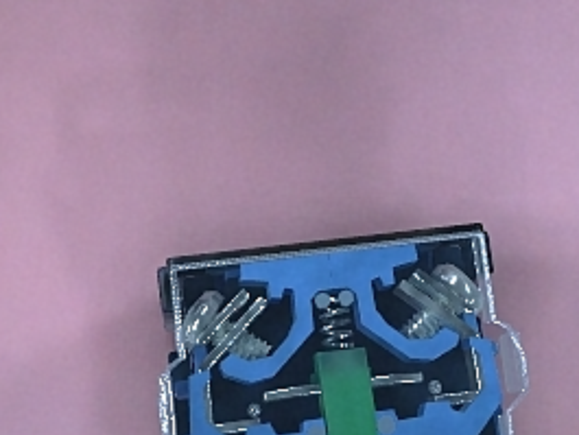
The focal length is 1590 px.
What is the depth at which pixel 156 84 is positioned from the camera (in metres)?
0.181

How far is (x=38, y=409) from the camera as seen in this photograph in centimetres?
17.7

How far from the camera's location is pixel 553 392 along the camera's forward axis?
0.182 meters

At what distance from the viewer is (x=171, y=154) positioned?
18.0 centimetres

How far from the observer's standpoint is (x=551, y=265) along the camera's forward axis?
0.601 ft

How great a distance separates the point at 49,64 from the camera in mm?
180

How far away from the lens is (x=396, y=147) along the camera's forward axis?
183mm

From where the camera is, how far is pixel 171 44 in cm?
18.1

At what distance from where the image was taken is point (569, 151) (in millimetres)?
185

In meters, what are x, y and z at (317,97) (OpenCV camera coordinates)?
(0.003, -0.014, 0.182)

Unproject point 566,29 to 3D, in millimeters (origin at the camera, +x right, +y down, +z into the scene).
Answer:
(33, -22, 186)
